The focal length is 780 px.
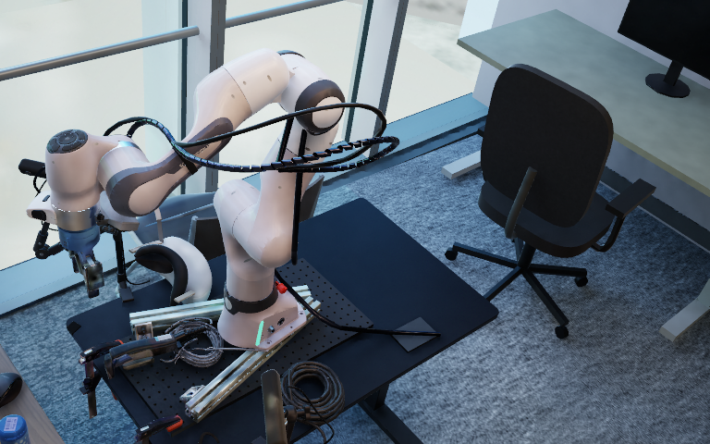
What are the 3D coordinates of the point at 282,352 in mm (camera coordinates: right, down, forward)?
(-181, 326, 1939)

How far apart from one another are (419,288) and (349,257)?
22.2cm

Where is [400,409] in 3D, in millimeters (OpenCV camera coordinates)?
(165, 676, 2810)

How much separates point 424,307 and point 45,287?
63.42 inches

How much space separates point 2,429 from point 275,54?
93.4 centimetres

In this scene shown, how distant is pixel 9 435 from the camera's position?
1.57 meters

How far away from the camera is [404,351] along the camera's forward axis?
2019 millimetres

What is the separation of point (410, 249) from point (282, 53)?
92.0cm

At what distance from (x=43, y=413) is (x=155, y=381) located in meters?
0.25

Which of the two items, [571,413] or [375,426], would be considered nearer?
[375,426]

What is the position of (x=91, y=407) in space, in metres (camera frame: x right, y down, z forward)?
(-0.657, 0.463, 1.942)

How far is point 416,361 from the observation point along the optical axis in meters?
2.00

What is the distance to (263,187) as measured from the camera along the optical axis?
1.65 meters

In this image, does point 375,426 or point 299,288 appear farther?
point 375,426

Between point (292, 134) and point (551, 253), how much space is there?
5.249 feet

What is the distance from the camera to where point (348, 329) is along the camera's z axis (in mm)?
1977

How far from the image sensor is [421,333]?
2060mm

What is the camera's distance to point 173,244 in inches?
81.99

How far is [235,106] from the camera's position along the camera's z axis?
1.45m

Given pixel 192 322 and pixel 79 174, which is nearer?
pixel 79 174

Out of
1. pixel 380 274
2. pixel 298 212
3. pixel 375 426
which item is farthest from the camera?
pixel 375 426

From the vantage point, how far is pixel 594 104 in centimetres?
245.9

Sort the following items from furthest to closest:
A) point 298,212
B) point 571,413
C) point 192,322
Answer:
point 571,413
point 192,322
point 298,212
